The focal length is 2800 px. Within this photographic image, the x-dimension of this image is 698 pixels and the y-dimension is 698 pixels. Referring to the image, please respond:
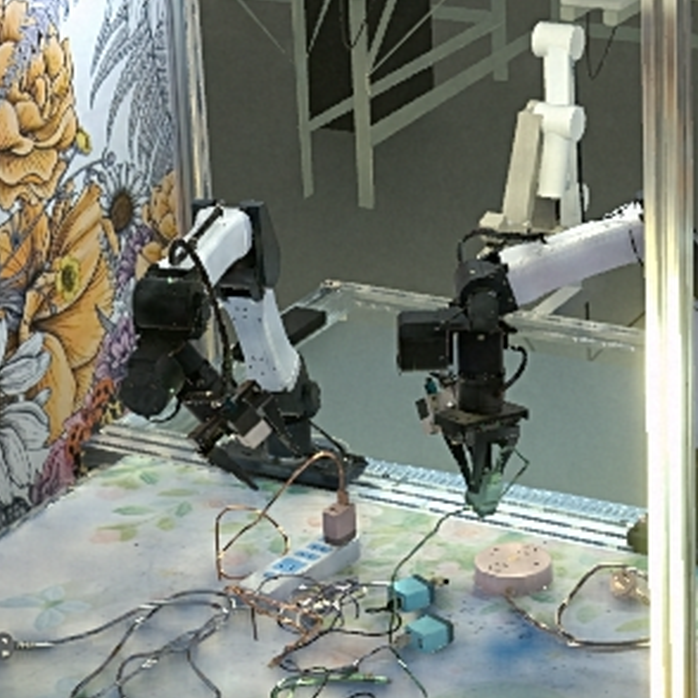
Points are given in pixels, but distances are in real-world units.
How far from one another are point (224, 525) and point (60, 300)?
0.41 m

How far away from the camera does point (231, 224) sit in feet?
11.19

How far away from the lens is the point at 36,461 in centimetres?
381.1

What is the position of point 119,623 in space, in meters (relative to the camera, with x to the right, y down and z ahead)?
(-0.276, 0.330, 3.395)

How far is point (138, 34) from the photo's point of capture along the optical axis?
12.698ft

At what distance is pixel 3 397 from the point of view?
146.59 inches

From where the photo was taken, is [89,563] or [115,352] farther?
[115,352]

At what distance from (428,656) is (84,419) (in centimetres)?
81.3

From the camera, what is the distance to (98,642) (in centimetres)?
335.3

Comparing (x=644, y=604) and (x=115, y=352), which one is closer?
(x=644, y=604)

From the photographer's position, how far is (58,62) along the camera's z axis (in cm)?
372.2

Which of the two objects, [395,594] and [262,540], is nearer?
[395,594]

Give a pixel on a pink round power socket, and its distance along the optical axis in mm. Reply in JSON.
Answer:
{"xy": [504, 575], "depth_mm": 3397}

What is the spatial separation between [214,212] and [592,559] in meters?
0.64

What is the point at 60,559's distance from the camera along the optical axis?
3.56m

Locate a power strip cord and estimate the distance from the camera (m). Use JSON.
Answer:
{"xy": [169, 601], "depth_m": 3.419}

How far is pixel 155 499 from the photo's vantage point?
3.72 metres

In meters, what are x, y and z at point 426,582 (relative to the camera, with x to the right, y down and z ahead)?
(0.093, 0.283, 3.394)

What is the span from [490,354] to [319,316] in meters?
0.92
